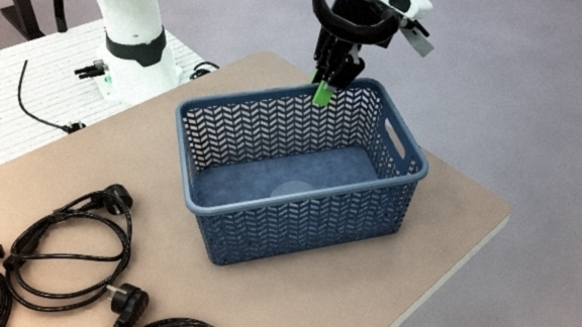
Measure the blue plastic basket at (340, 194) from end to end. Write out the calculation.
True size ≈ 31.1 cm
Edge pixels: (182, 186), (419, 146)
Apparent size = √((419 - 182)² + (186 - 146)²) = 240 px
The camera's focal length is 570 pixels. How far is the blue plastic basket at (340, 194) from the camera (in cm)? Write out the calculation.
Depth = focal length × true size / apparent size = 570 × 31.1 / 240 = 73.9 cm
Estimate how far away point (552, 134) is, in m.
2.429
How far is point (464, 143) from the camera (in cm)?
235.9
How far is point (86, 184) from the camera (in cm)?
85.8
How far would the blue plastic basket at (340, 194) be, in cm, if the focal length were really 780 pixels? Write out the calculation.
Depth = focal length × true size / apparent size = 780 × 31.1 / 240 = 101.1 cm
